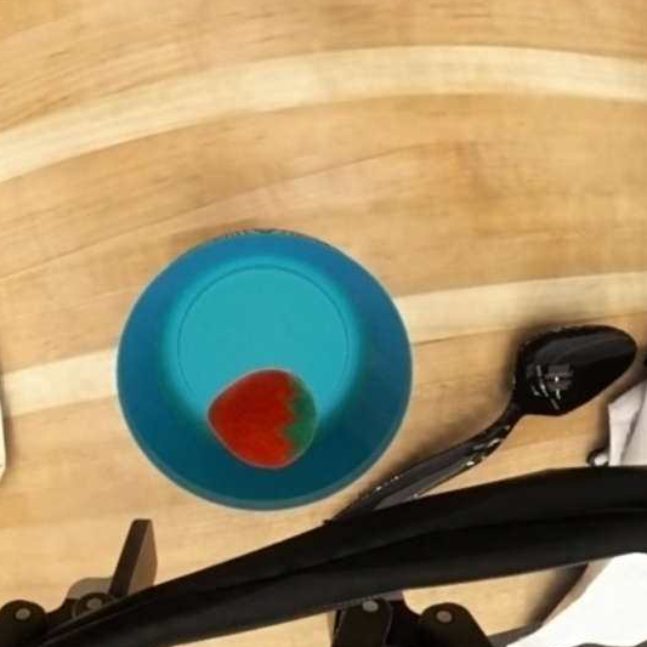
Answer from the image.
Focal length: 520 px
**Question:** The red toy strawberry at (255, 415) vs the black spoon at (562, 363), which is nearer the lens?
**Answer:** The red toy strawberry.

**Question:** The spot at (478, 113) vs the spot at (605, 616), which is nearer the lens?
**Answer:** The spot at (478, 113).

**Question:** The spot at (41, 4) vs the spot at (175, 541), which is nearer the lens?
**Answer:** The spot at (41, 4).

